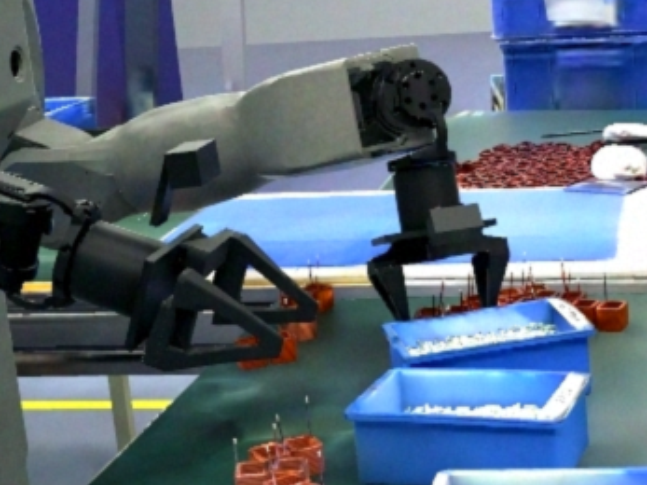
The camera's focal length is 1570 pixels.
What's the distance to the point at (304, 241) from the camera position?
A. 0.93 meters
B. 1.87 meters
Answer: B. 1.87 meters
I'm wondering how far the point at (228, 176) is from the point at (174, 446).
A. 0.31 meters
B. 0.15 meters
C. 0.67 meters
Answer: A. 0.31 meters
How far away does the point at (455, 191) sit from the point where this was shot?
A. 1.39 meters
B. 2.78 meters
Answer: A. 1.39 meters
